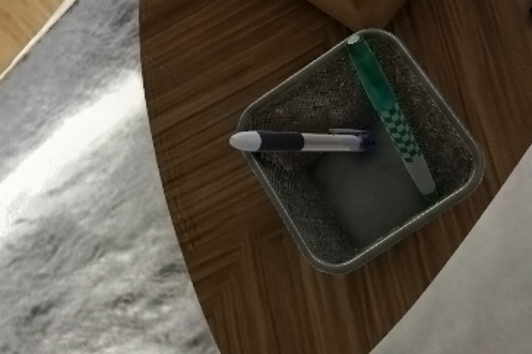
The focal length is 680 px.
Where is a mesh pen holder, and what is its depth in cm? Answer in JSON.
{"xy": [373, 212], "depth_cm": 43.7}
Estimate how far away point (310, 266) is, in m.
0.44
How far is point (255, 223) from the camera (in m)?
0.46
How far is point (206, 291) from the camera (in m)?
0.46
